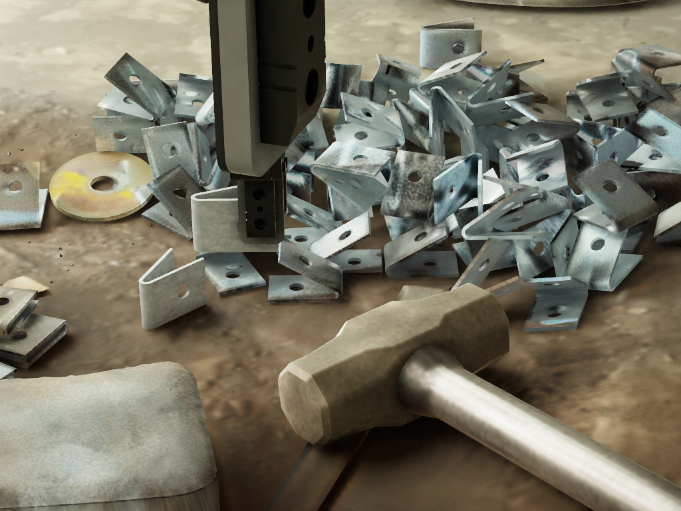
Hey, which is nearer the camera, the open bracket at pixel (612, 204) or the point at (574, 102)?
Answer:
The open bracket at pixel (612, 204).
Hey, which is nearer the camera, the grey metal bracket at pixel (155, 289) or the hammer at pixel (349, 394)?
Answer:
The hammer.
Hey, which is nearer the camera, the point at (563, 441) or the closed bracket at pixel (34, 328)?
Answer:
The point at (563, 441).
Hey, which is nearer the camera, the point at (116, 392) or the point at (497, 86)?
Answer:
The point at (116, 392).
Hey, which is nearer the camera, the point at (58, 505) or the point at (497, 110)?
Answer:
The point at (58, 505).
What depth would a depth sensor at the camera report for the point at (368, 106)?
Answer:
106.3 cm.
